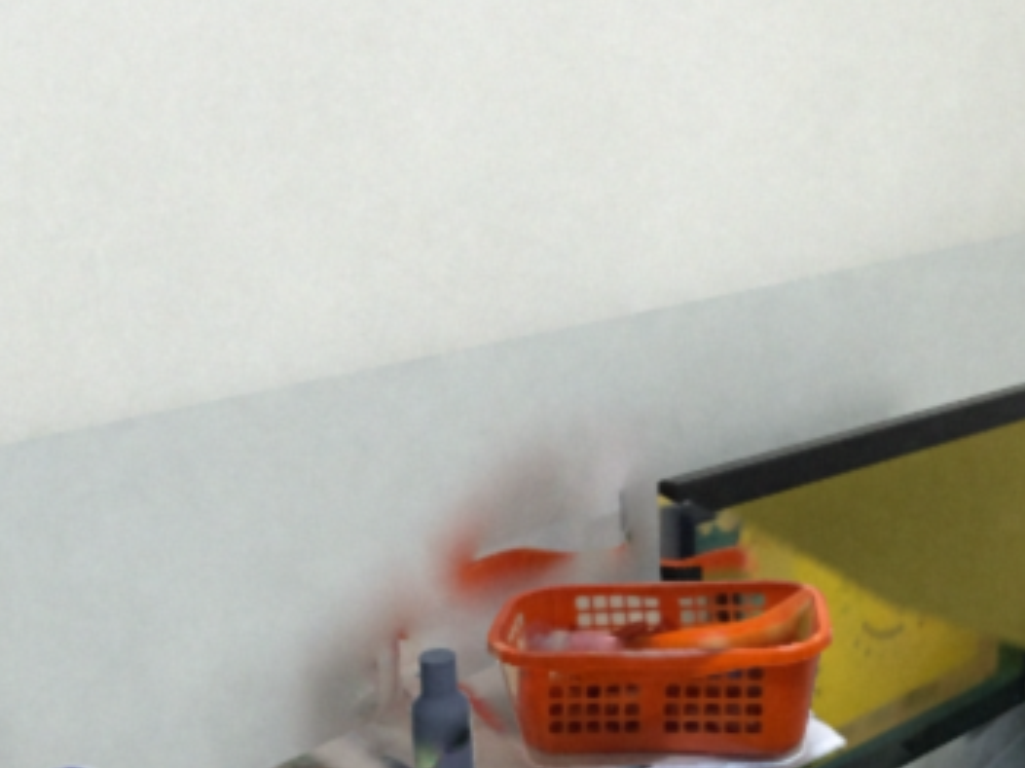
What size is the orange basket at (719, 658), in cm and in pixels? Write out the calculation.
Physical size ≈ 16.2 cm
Edges: (505, 677), (817, 670)
Size in the image = √((817 − 505)² + (677 − 670)²) = 312 px
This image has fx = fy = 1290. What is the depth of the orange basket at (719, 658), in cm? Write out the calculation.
Distance from the camera = focal length × physical size / size in the image = 1290 × 16.2 / 312 = 67.0 cm
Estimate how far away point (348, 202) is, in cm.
74.5
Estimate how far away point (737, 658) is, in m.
0.64
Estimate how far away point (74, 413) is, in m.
0.63
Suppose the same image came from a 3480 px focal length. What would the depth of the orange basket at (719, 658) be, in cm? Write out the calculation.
Distance from the camera = focal length × physical size / size in the image = 3480 × 16.2 / 312 = 180.7 cm
